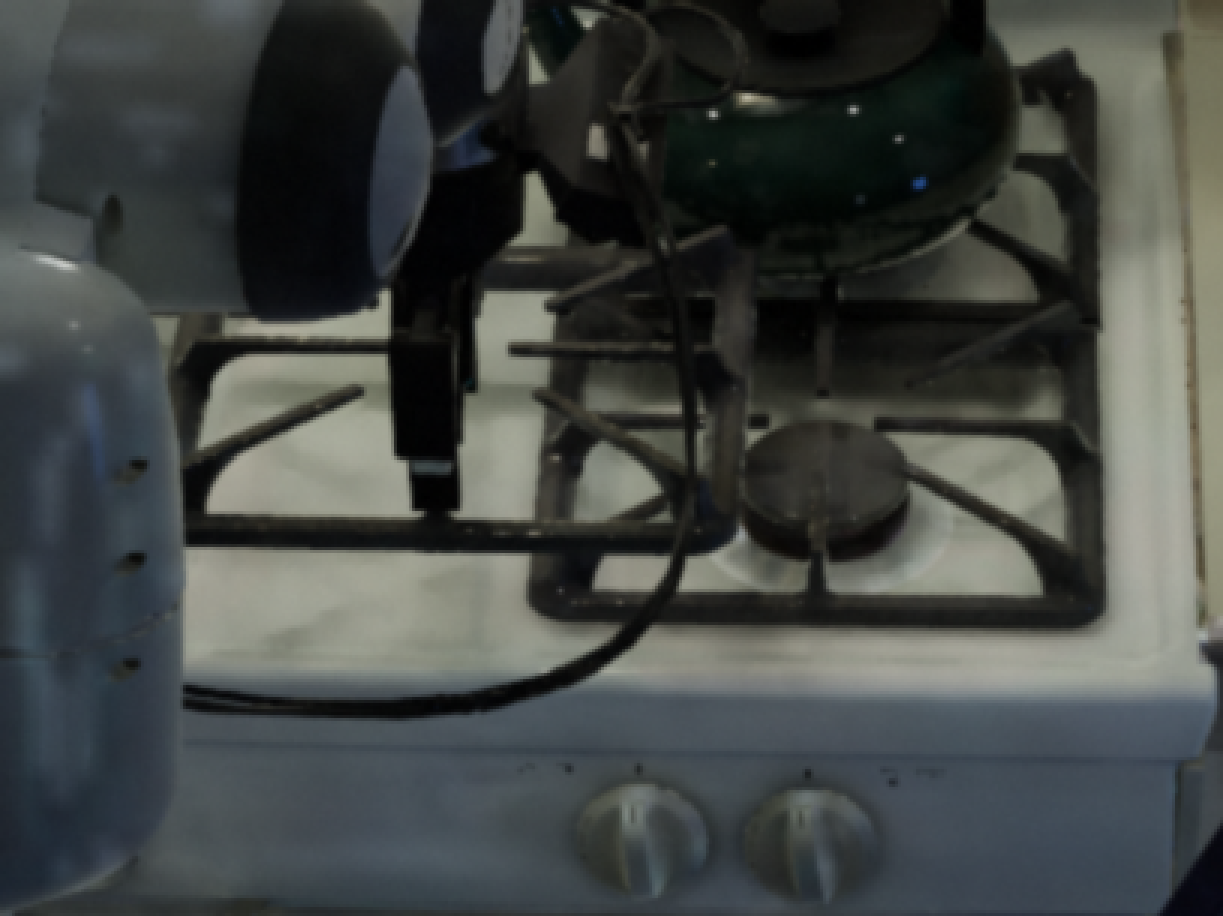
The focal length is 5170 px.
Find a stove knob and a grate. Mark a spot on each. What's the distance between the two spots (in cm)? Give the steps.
Stove knob: pixel (638, 836), depth ≈ 227.9 cm
Grate: pixel (1053, 85), depth ≈ 264.4 cm
Offset across the image ≈ 42.1 cm
Depth offset = 264.4 - 227.9 = 36.5 cm
Distance = √(offset across the image² + depth offset²) = √(42.1² + 36.5²) = 55.7 cm
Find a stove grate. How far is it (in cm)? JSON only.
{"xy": [190, 364], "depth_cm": 232.4}
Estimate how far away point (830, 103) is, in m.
2.42
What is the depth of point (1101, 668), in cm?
229.2
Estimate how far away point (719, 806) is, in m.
2.30
